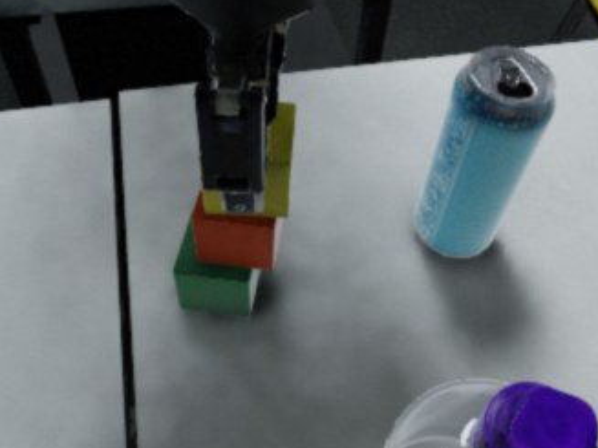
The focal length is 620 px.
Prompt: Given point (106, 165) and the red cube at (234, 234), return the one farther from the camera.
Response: point (106, 165)

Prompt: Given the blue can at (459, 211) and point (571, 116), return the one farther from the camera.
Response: point (571, 116)

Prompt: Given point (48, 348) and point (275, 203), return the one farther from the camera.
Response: point (48, 348)

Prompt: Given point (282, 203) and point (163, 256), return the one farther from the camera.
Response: point (163, 256)

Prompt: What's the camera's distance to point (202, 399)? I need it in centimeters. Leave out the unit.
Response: 41.6

